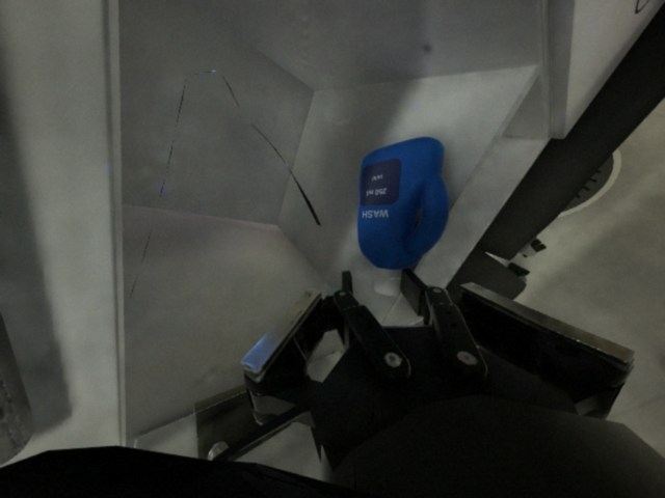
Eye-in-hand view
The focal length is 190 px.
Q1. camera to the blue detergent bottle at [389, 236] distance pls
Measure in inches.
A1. 6.1 in

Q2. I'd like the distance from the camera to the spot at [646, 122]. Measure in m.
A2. 0.423 m

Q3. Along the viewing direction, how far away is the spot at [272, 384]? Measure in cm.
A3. 6.9 cm

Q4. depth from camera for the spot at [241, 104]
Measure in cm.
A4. 26.4 cm

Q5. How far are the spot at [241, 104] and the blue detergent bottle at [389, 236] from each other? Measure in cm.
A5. 27.6 cm

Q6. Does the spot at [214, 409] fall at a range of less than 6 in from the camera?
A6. yes

